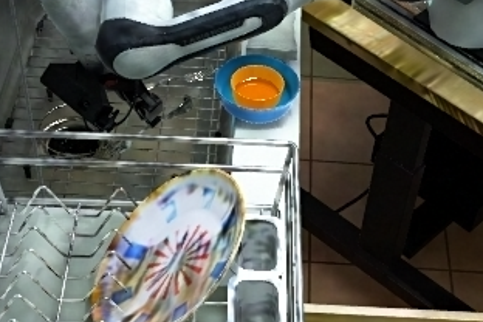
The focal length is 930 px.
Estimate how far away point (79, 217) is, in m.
1.156
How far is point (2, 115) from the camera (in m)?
1.583
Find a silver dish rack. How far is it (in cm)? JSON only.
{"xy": [290, 321], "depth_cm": 97.4}
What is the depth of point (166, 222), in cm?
107.0
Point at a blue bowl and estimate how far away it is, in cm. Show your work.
Position in the image: (287, 70)
Opposite edges: (217, 88), (298, 88)
Apparent size = 298 - 217 = 81 px
Real size ~ 11.4 cm
Distance = focal length * real size / apparent size = 930 * 11.4 / 81 = 130.9 cm
